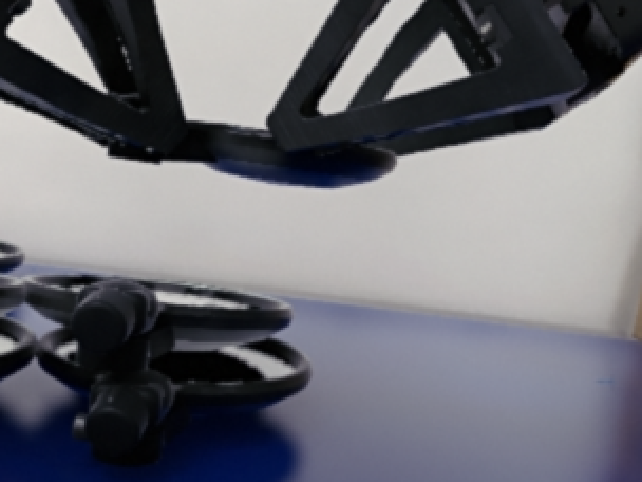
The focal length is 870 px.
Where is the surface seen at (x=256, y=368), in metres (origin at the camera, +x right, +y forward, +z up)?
(-0.019, 0.246, -0.037)

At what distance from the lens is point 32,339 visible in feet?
0.765

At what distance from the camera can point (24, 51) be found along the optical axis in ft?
0.708

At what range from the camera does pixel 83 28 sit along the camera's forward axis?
0.265 m

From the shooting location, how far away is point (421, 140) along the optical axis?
333mm

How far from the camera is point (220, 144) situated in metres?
0.265

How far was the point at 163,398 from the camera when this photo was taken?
0.642ft

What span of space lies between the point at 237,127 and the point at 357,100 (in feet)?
0.284

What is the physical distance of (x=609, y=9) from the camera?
22.8 cm

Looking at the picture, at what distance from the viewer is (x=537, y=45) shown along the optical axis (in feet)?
0.695

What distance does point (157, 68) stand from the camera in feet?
0.822

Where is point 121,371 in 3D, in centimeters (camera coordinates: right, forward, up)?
(-4.6, 19.4, -3.0)

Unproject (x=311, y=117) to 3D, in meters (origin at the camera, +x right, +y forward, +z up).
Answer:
(-0.003, 0.247, 0.034)

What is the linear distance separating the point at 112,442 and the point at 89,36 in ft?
0.446
